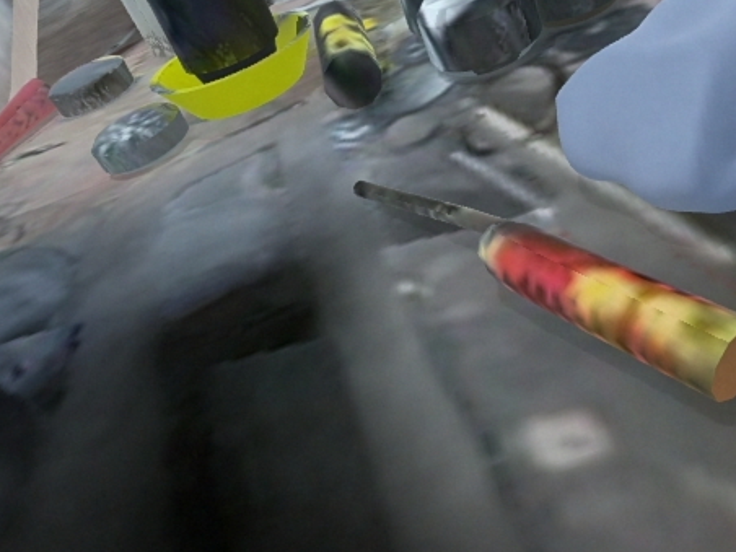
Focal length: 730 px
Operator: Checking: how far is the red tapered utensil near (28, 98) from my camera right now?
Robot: 19.2 in
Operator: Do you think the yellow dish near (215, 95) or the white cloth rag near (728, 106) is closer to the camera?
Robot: The white cloth rag
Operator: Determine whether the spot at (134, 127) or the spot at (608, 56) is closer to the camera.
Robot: The spot at (608, 56)
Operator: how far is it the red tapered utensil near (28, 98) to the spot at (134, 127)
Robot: 6.4 in
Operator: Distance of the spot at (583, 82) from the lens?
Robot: 8.2 in
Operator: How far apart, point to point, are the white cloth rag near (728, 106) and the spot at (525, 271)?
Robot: 2.6 in
